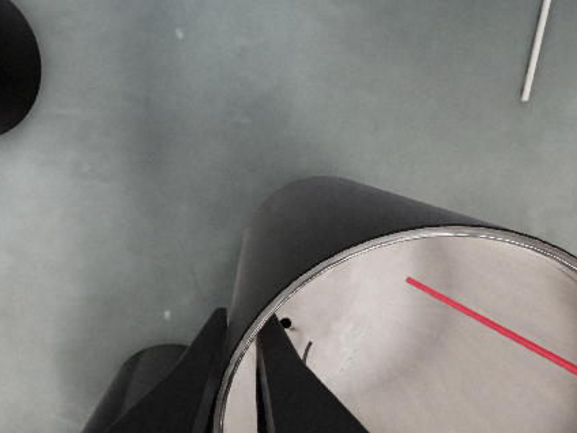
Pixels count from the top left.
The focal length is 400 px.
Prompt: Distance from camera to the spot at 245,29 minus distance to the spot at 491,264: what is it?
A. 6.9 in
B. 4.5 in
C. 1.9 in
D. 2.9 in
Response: B

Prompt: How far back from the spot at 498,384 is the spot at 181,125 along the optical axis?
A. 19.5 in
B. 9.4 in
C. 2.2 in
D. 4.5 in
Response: D

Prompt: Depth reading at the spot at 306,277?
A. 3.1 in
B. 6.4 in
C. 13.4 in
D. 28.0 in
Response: A

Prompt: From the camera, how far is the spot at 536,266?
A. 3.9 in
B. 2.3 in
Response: A

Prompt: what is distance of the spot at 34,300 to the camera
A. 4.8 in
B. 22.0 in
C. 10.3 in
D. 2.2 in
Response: C

